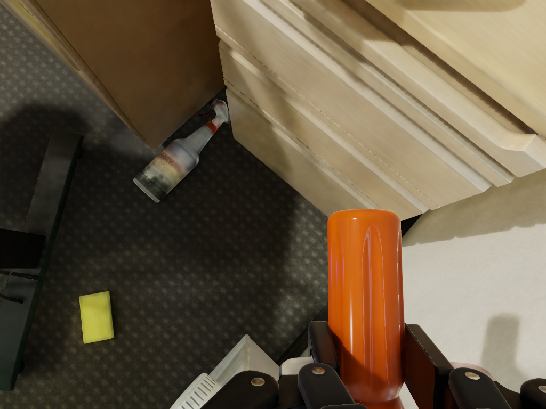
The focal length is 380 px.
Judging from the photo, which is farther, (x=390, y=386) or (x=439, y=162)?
(x=439, y=162)

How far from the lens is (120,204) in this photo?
999 mm

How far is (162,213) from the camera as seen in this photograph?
100.2 cm

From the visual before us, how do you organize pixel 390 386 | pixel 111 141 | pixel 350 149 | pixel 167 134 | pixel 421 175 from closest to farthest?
pixel 390 386 < pixel 421 175 < pixel 350 149 < pixel 167 134 < pixel 111 141

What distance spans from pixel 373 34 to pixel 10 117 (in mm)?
1055

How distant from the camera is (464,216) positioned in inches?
26.64

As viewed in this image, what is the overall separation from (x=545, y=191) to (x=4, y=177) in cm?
117.4

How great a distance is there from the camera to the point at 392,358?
13.7cm

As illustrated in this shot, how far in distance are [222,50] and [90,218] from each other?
2.094ft

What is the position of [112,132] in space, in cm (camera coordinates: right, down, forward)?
(-43.6, -19.6, 103.2)

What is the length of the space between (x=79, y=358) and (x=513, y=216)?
97.0 centimetres

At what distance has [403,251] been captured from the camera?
0.820m

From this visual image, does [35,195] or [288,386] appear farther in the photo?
[35,195]

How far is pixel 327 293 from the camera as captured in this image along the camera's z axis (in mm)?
989

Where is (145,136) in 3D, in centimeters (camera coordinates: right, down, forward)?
(-27.8, -14.8, 82.6)

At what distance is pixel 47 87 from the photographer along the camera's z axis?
1044 millimetres

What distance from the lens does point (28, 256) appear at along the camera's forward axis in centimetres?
84.5
